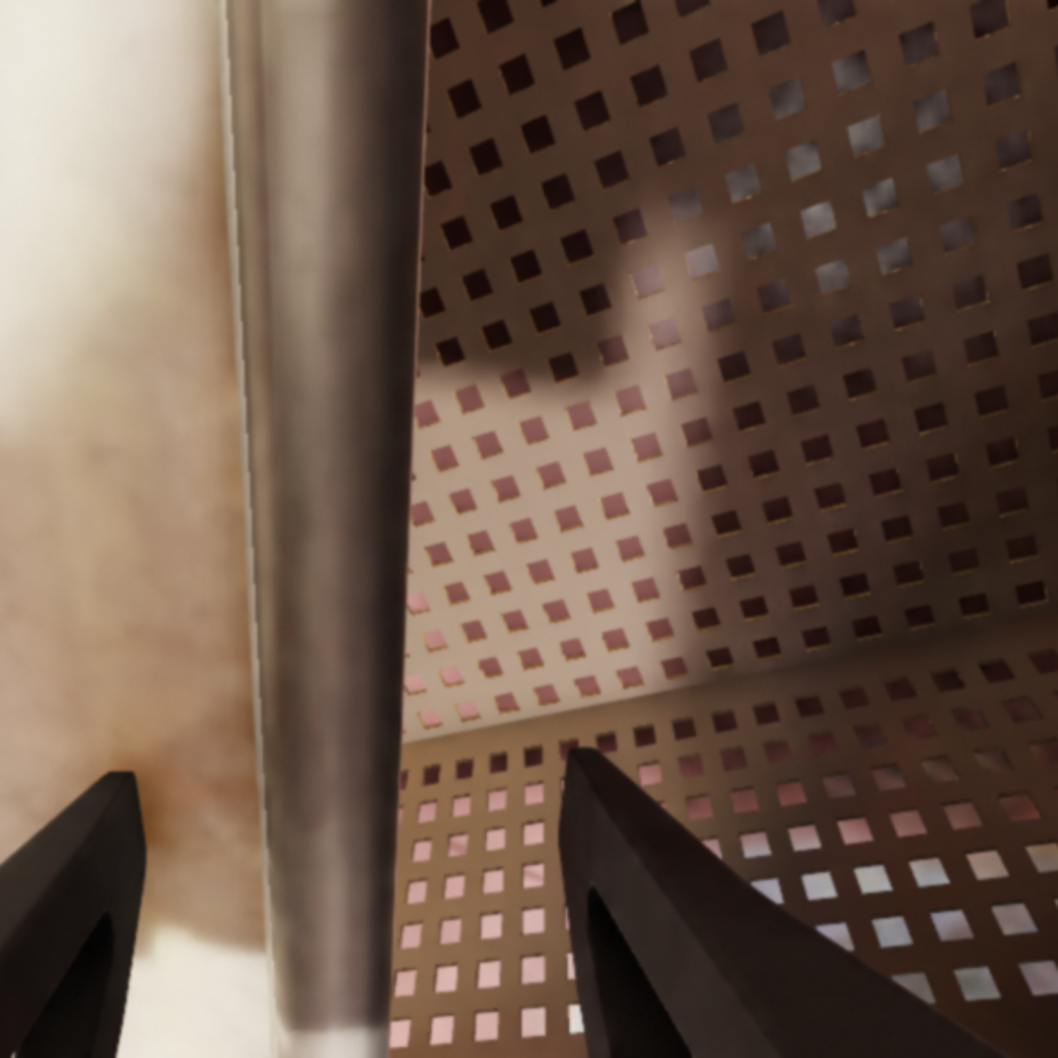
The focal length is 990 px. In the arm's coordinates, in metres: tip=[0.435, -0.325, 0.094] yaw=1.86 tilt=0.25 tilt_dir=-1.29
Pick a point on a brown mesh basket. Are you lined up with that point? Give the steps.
Brown mesh basket: at (1009, 638)
Spot straight below the gripper: (516, 361)
Offset right in the picture ≈ 0.128 m
Offset up in the picture ≈ -0.059 m
Picture right, in the arm's axes = (cos(yaw), sin(yaw)) = (cos(1.86), sin(1.86)) = (-0.285, 0.958)
Picture up, in the arm's axes = (-sin(yaw), cos(yaw)) = (-0.958, -0.285)
Move = offset right × picture right + offset up × picture up = 0.128 × (-0.285, 0.958) + (-0.059) × (-0.958, -0.285) = (0.020, 0.139) m
Goal = tip + move = (0.435, -0.325) + (0.020, 0.139) = (0.455, -0.186) m
Length of the move = √(0.020² + 0.139²) = 0.140 m
Lined up (within 0.02 m)? 0.140 ≥ 0.02, so no
